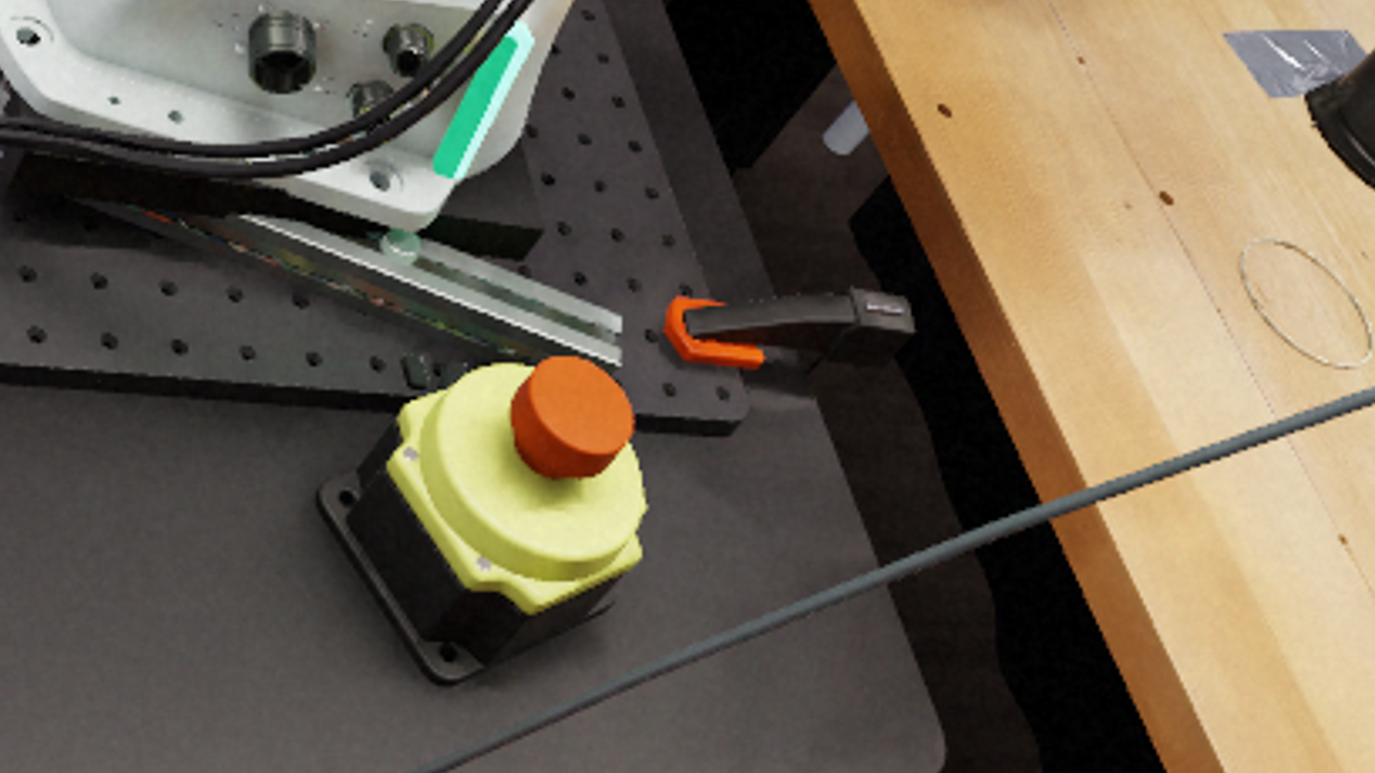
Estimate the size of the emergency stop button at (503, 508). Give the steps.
Physical span: about 10.1 cm
Opposite edges: (363, 577), (631, 447)
Span in the image = sqrt((631 - 363)^2 + (577 - 447)^2) = 298 px
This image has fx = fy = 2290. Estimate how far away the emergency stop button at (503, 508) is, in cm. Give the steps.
Depth = focal length * physical span / span in the image = 2290 * 10.1 / 298 = 77.6 cm
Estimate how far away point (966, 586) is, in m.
2.20
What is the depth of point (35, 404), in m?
0.76
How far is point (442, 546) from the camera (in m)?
0.74
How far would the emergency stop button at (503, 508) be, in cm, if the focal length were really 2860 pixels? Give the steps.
Depth = focal length * physical span / span in the image = 2860 * 10.1 / 298 = 96.9 cm
